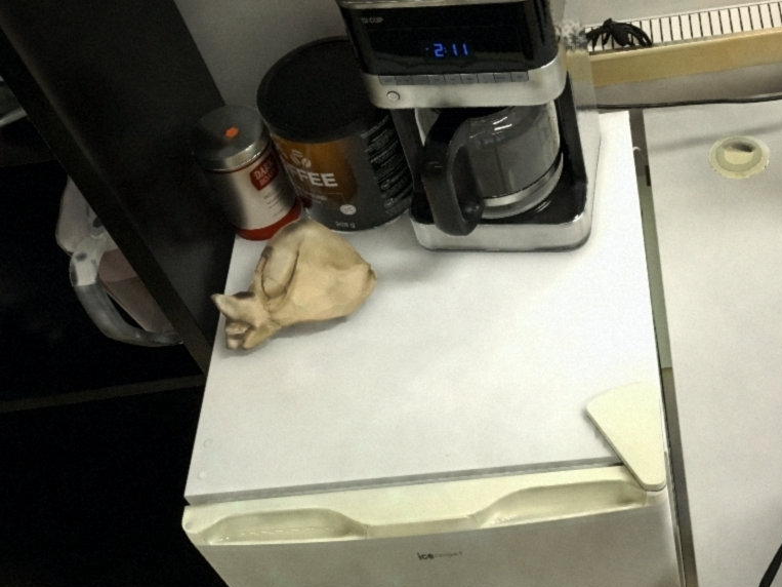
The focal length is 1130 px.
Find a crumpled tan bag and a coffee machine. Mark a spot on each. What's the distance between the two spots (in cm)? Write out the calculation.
Crumpled tan bag: pixel (296, 279), depth ≈ 122.0 cm
Coffee machine: pixel (506, 3), depth ≈ 100.4 cm
Difference across the image ≈ 34.8 cm
Depth difference = 122.0 − 100.4 = 21.6 cm
Straight-line distance = √(difference across the image² + depth difference²) = √(34.8² + 21.6²) = 41.0 cm
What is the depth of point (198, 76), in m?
1.352
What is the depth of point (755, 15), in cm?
145.7
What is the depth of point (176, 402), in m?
1.943
